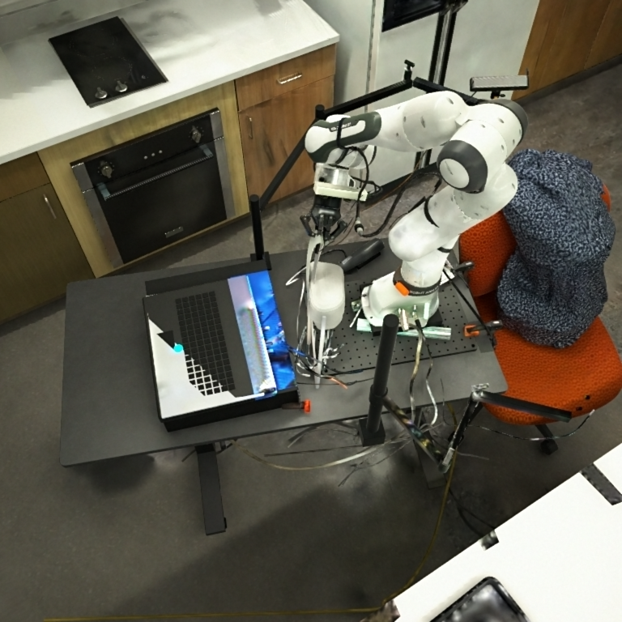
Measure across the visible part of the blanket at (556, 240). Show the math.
Physical size ≈ 61.7 cm
Endpoints: (548, 345), (564, 153)
Apparent size = √((564 − 548)² + (345 − 153)²) = 193 px
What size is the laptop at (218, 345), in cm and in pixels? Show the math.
Physical size ≈ 30.0 cm
Endpoints: (150, 360), (263, 336)
Apparent size = √((263 − 150)² + (360 − 336)²) = 116 px
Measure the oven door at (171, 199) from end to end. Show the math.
Physical size ≈ 58.9 cm
Endpoints: (98, 230), (229, 175)
Apparent size = √((229 − 98)² + (230 − 175)²) = 142 px
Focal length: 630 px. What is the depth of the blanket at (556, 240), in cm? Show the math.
Distance = focal length × physical size ÷ apparent size = 630 × 61.7 ÷ 193 = 201.4 cm
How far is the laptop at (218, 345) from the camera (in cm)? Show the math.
Distance = focal length × physical size ÷ apparent size = 630 × 30.0 ÷ 116 = 162.9 cm
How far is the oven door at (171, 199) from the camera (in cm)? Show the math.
Distance = focal length × physical size ÷ apparent size = 630 × 58.9 ÷ 142 = 261.3 cm
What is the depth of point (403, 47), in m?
2.477
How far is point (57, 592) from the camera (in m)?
2.152
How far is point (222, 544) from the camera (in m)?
2.239
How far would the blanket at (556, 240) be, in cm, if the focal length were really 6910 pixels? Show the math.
Distance = focal length × physical size ÷ apparent size = 6910 × 61.7 ÷ 193 = 2209.1 cm
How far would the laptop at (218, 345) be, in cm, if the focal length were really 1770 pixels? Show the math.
Distance = focal length × physical size ÷ apparent size = 1770 × 30.0 ÷ 116 = 457.8 cm
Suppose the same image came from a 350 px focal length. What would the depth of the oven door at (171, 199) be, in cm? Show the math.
Distance = focal length × physical size ÷ apparent size = 350 × 58.9 ÷ 142 = 145.2 cm
